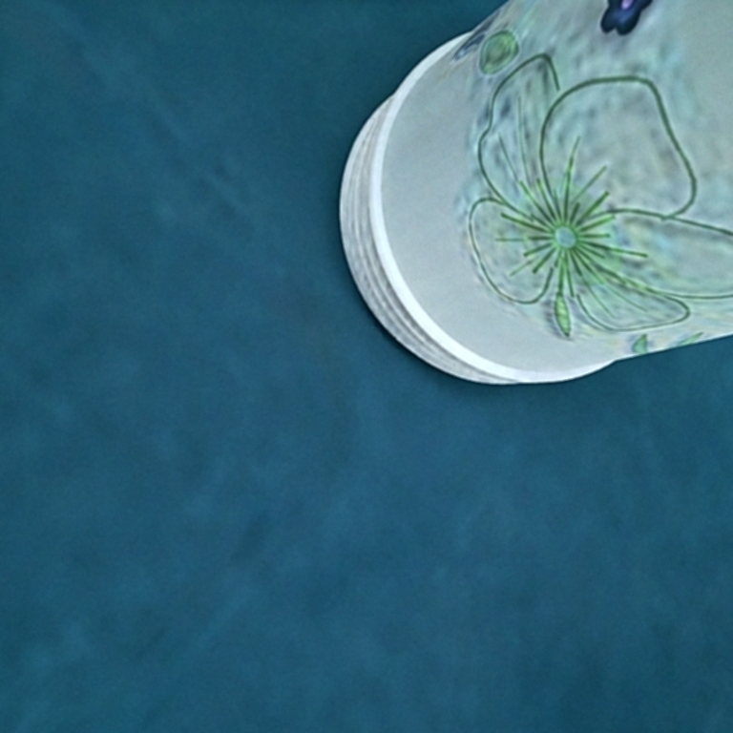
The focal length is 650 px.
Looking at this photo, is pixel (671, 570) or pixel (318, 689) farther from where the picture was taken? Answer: For pixel (671, 570) versus pixel (318, 689), the deeper object is pixel (671, 570).
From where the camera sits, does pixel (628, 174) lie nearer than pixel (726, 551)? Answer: Yes.
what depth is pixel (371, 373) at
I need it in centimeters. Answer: The distance from the camera to pixel (371, 373) is 14.5 centimeters.
